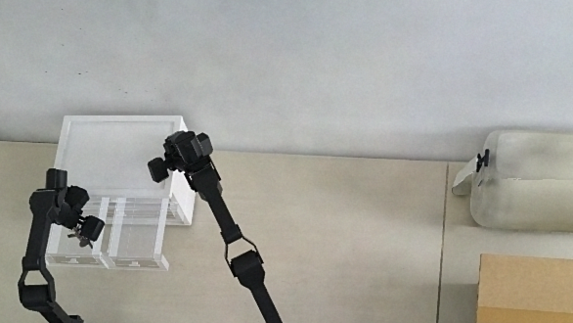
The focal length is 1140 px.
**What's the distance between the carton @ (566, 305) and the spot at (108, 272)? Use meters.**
around 1.3 meters

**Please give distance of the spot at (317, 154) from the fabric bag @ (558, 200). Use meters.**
around 0.7 meters

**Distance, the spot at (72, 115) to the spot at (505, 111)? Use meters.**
around 1.2 meters

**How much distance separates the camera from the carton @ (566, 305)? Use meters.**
around 2.8 meters

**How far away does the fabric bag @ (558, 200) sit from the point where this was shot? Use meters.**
around 2.9 meters

